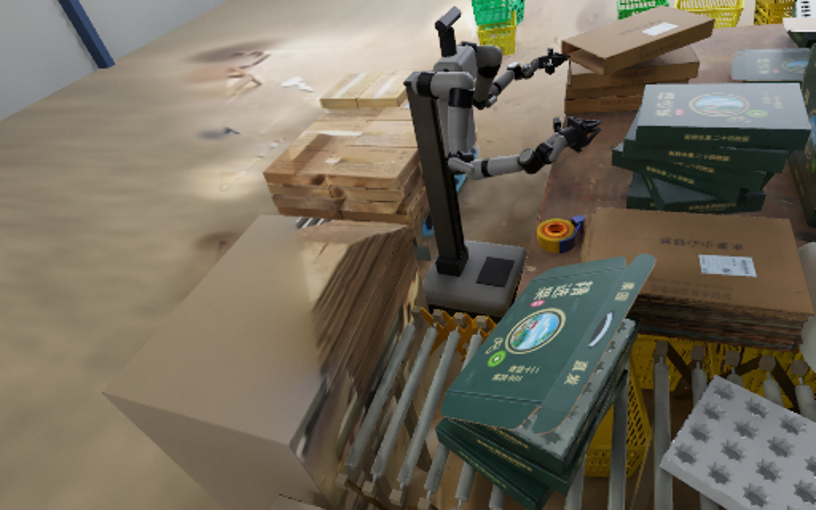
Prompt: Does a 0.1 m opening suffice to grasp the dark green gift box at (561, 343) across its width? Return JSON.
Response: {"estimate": false}

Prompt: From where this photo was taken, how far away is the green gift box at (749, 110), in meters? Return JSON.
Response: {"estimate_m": 1.46}

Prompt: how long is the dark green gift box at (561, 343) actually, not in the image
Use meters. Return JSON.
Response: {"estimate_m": 0.52}

